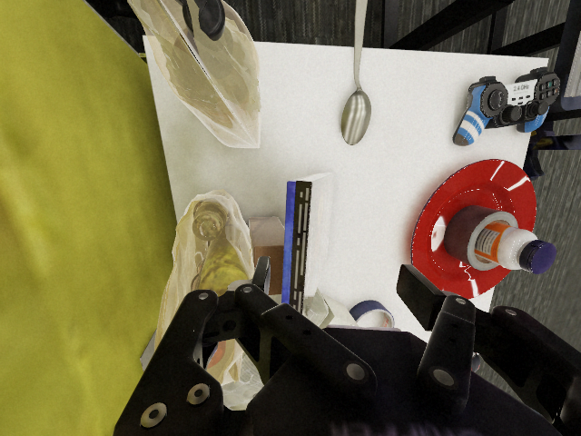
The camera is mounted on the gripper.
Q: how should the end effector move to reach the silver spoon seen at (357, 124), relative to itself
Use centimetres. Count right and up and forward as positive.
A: (6.1, 11.5, 18.3)
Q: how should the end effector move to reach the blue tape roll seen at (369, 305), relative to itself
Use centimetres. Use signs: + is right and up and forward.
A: (10.7, -17.7, 19.3)
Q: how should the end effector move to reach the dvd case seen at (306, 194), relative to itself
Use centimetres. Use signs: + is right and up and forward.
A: (-1.7, 4.6, 2.4)
